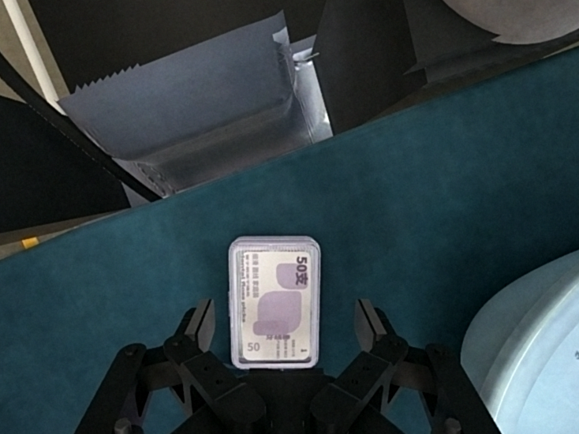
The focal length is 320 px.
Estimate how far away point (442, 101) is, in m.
0.208
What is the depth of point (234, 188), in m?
0.214
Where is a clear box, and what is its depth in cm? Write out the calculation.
Pixel: (277, 319)
Edges: (228, 303), (319, 303)
Apparent size = 319 - 228 = 91 px
Physical size ≈ 5.8 cm
Depth = focal length × physical size / apparent size = 320 × 5.8 / 91 = 20.4 cm
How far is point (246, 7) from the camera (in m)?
0.697
